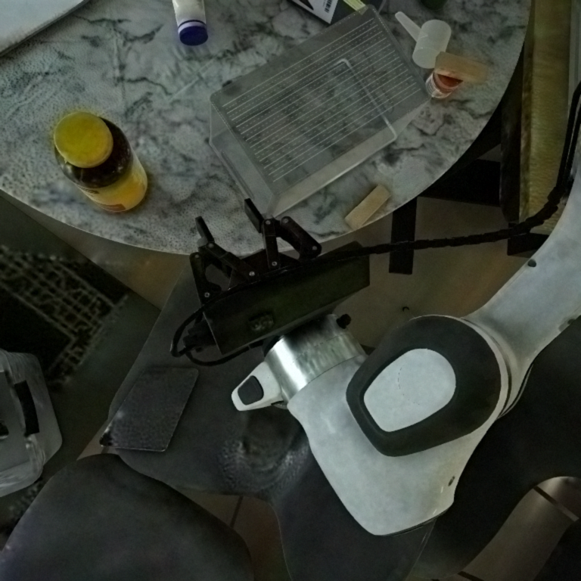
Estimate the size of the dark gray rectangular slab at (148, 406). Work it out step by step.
Actual size ≈ 16.4 cm
Edge pixels: (130, 449), (166, 367)
Size in pixels = sqrt((166 - 130)^2 + (449 - 367)^2) = 90 px
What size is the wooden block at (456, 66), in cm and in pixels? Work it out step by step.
Actual size ≈ 7.8 cm
Edge pixels: (435, 61), (487, 75)
Size in pixels = sqrt((487 - 435)^2 + (75 - 61)^2) = 54 px
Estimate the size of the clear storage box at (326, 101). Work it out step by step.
Actual size ≈ 27.1 cm
Edge pixels: (226, 167), (404, 51)
Size in pixels = sqrt((404 - 226)^2 + (167 - 51)^2) = 212 px
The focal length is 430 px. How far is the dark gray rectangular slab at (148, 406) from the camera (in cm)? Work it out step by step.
Depth = focal length * actual size / size in pixels = 430 * 16.4 / 90 = 78.4 cm
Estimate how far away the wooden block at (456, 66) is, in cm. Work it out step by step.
Depth = focal length * actual size / size in pixels = 430 * 7.8 / 54 = 62.1 cm
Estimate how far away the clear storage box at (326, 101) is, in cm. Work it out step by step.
Depth = focal length * actual size / size in pixels = 430 * 27.1 / 212 = 55.0 cm
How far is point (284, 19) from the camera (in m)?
0.655
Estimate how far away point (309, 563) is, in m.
0.692
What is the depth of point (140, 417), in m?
0.836
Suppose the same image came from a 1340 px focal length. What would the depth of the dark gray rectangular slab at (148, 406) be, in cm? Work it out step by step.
Depth = focal length * actual size / size in pixels = 1340 * 16.4 / 90 = 244.2 cm
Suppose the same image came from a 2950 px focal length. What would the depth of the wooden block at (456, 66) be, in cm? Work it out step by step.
Depth = focal length * actual size / size in pixels = 2950 * 7.8 / 54 = 426.1 cm
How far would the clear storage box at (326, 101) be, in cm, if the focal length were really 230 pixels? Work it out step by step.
Depth = focal length * actual size / size in pixels = 230 * 27.1 / 212 = 29.4 cm
